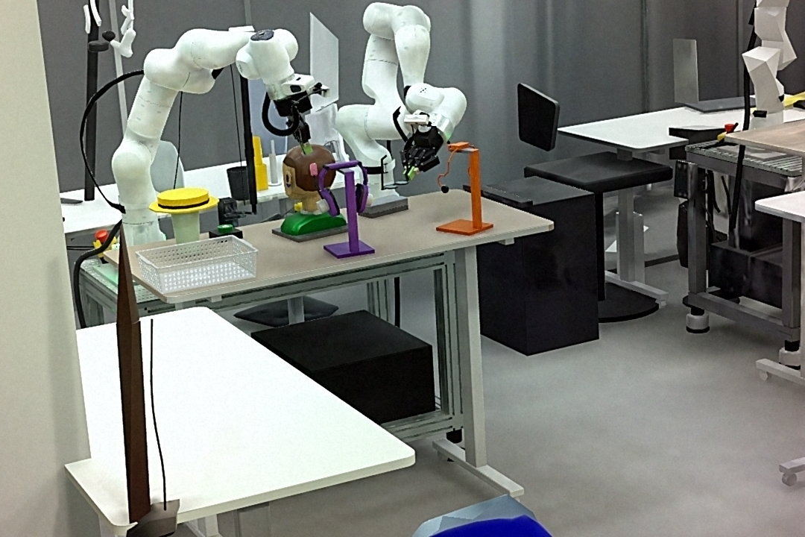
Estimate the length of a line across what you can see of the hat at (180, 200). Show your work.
Actual size ≈ 18.3 cm
Edges: (154, 202), (216, 198)
Size in the image = √((216 - 154)² + (202 - 198)²) = 62 px
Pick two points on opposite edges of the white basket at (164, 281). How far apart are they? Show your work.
Actual size ≈ 32.7 cm
Edges: (141, 274), (257, 253)
Size in the image = √((257 - 141)² + (274 - 253)²) = 118 px
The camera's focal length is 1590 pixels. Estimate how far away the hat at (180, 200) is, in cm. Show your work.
Depth = focal length · actual size / size in the image = 1590 · 18.3 / 62 = 469.3 cm
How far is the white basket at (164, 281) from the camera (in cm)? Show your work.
Depth = focal length · actual size / size in the image = 1590 · 32.7 / 118 = 440.6 cm
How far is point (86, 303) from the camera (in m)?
5.134
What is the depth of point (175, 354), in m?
3.704
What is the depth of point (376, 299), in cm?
559.4
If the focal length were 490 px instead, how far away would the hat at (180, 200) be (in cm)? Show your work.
Depth = focal length · actual size / size in the image = 490 · 18.3 / 62 = 144.6 cm
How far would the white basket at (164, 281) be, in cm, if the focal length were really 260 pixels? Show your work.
Depth = focal length · actual size / size in the image = 260 · 32.7 / 118 = 72.1 cm
